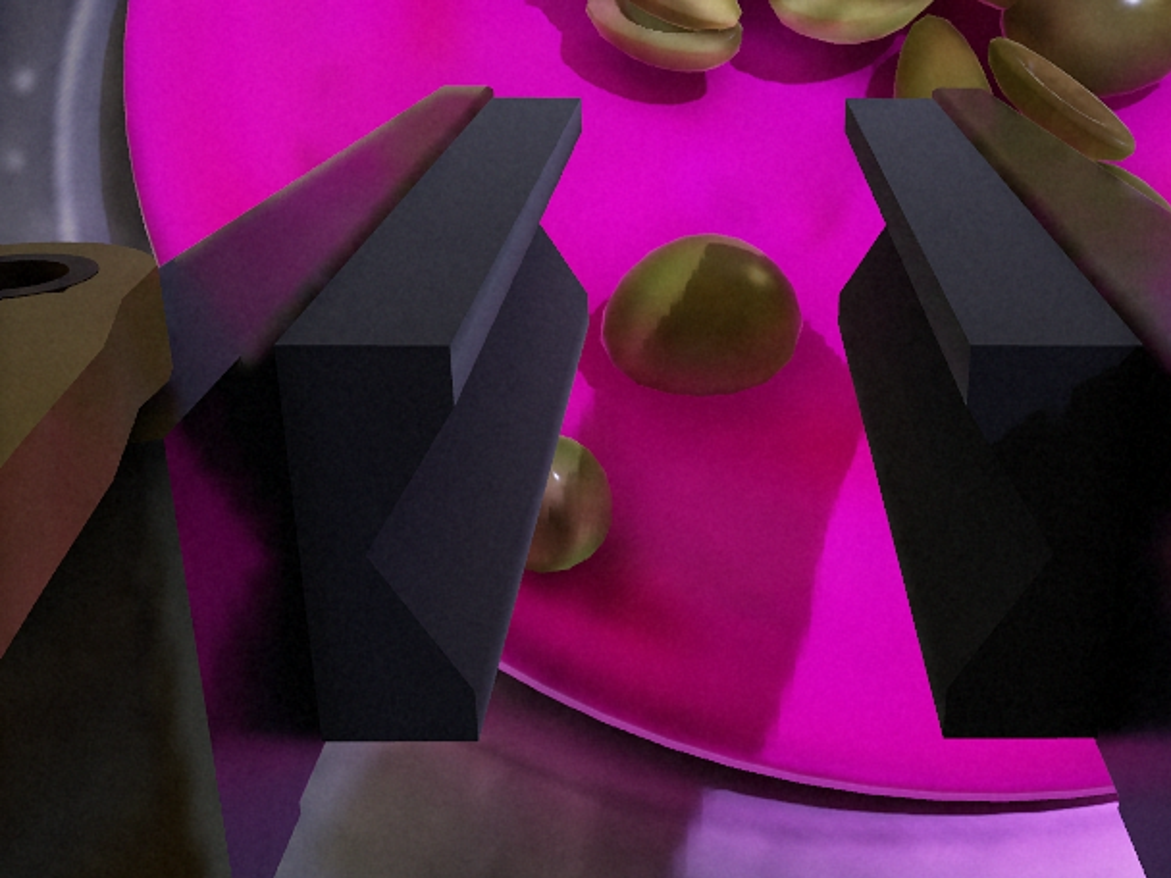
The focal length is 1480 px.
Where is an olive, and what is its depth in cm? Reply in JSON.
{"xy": [730, 345], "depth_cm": 13.9}
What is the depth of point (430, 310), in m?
0.068
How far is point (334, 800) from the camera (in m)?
0.129
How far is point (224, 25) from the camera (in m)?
0.156
